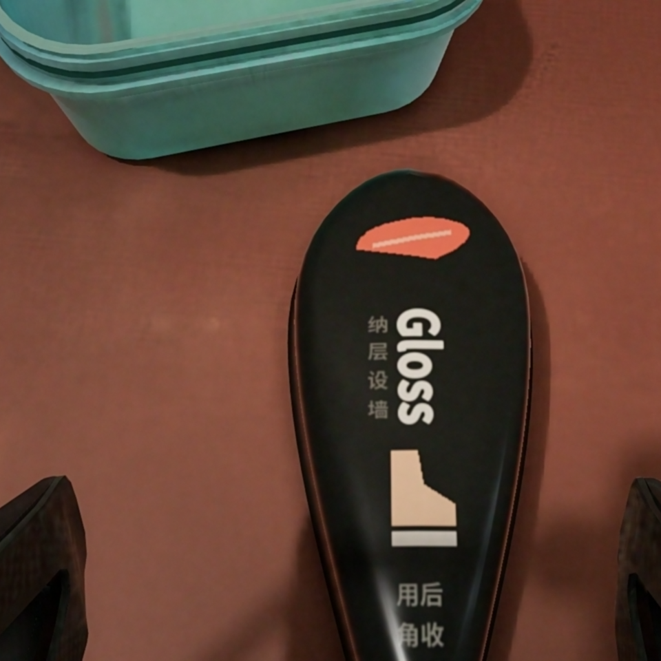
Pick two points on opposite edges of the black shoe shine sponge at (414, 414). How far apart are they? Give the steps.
True span ≈ 5.2 cm
Edges: (292, 414), (530, 414)
Apparent span = 530 - 292 = 238 px
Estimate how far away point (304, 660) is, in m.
0.181
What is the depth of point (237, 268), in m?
0.216
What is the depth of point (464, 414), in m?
0.166
